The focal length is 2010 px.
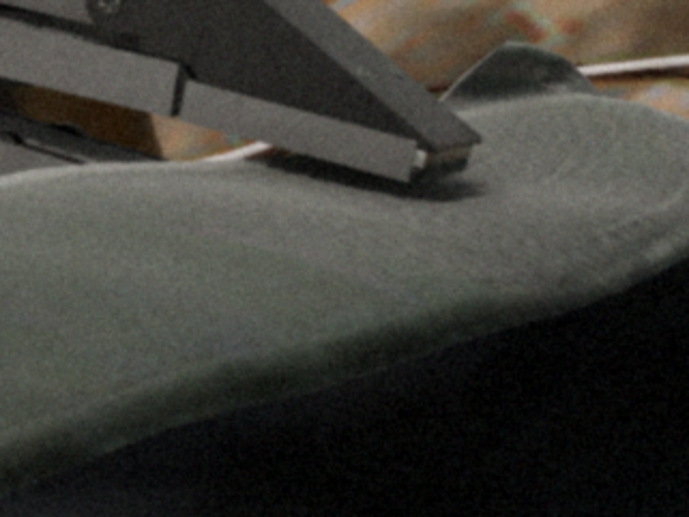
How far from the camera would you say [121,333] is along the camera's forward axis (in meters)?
0.17

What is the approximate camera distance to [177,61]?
11.81 inches

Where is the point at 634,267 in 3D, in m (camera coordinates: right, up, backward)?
(0.040, -0.001, -0.274)

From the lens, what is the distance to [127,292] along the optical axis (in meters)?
0.18

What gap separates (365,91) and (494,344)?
5.11 inches

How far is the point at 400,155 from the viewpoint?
28.8 cm

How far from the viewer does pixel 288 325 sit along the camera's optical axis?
0.613 ft

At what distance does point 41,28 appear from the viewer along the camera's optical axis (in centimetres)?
30.7

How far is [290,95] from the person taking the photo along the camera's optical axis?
29.3 centimetres

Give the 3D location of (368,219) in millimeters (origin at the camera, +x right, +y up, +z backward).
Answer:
(3, 5, -257)

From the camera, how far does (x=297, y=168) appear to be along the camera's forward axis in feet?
0.99

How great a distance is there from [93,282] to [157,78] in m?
0.12

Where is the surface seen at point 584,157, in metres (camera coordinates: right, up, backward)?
(0.044, 0.019, -0.369)

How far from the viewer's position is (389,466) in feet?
1.14
